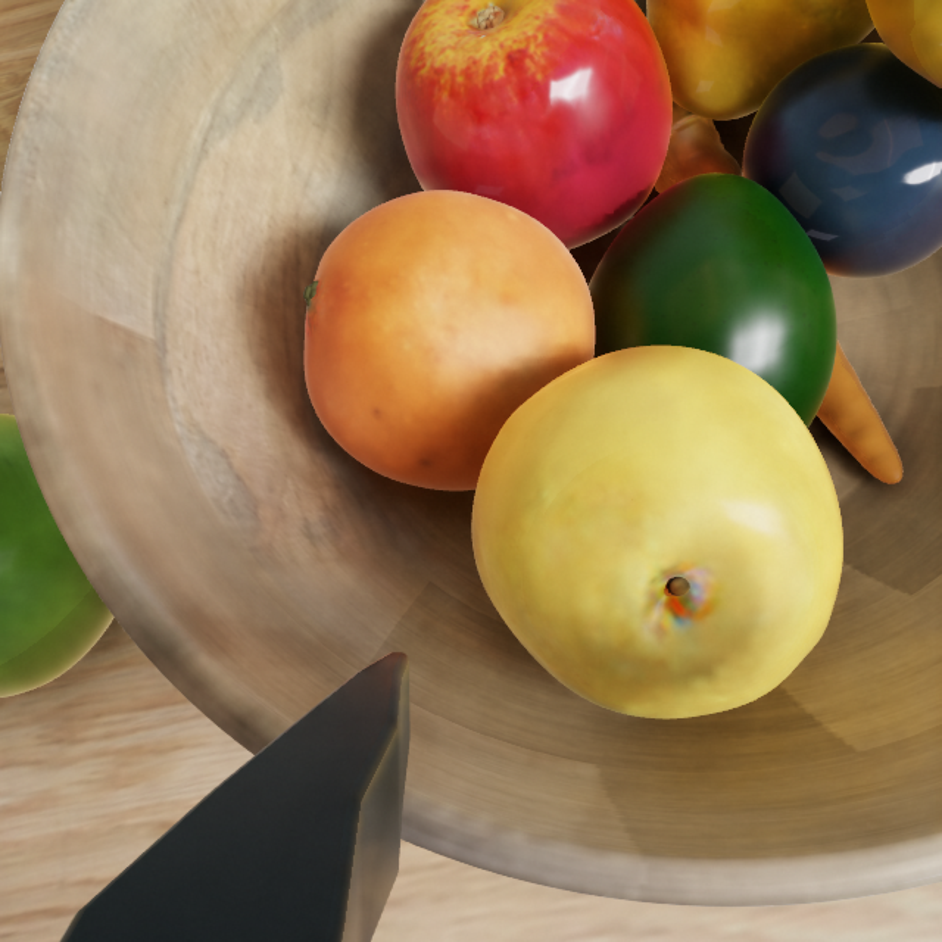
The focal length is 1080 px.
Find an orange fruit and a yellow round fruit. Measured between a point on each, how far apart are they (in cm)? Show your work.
Orange fruit: pixel (445, 331), depth ≈ 24.2 cm
Yellow round fruit: pixel (645, 467), depth ≈ 19.4 cm
Difference across the image ≈ 4.8 cm
Depth difference = 24.2 − 19.4 = 4.8 cm
Total distance = √(difference across the image² + depth difference²) = √(4.8² + 4.8²) = 6.8 cm
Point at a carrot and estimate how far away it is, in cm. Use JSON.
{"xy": [882, 457], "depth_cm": 28.5}
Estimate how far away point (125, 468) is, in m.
0.24
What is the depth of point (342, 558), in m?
0.27
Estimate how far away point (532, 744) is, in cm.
22.5
